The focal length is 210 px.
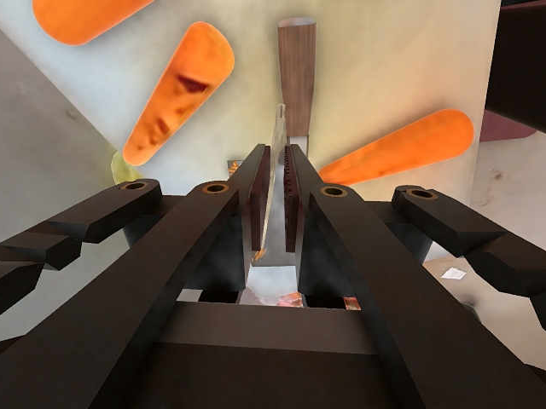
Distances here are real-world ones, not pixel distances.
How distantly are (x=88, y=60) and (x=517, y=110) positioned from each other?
0.607m

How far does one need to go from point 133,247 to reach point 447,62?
0.261 metres

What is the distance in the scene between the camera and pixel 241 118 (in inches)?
8.07

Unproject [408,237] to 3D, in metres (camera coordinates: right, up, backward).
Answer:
(0.030, -0.007, -0.047)

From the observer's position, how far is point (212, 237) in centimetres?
3.7

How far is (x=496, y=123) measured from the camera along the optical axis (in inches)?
23.76

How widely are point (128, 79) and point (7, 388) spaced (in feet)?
0.775

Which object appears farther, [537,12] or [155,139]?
[537,12]

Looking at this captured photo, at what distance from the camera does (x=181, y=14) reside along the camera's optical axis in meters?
0.157

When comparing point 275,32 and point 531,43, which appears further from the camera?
point 531,43

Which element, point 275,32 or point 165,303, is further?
point 275,32

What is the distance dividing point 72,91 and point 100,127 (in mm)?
34

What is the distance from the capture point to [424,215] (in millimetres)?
40

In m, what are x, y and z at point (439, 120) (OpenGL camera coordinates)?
(0.145, 0.073, -0.184)

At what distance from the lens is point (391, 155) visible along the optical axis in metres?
0.198

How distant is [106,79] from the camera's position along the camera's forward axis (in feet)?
0.597

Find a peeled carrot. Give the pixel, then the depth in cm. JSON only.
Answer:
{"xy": [374, 160], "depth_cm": 20.4}

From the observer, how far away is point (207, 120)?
0.206 meters
